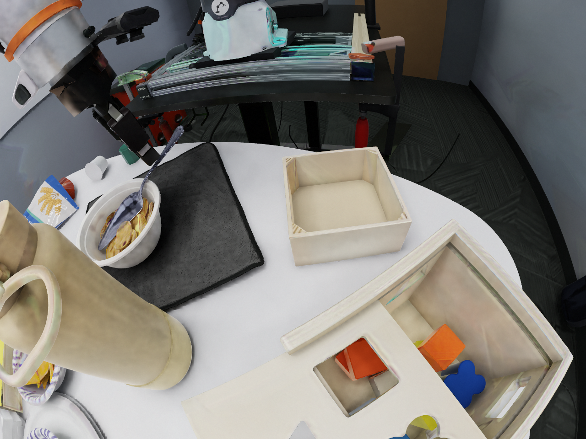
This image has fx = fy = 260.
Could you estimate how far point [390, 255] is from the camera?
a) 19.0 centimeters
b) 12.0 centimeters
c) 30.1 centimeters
c
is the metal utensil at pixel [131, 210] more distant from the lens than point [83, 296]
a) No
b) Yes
b
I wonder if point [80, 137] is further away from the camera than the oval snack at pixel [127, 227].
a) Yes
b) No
a
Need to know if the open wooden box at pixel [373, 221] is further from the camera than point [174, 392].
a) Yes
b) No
a
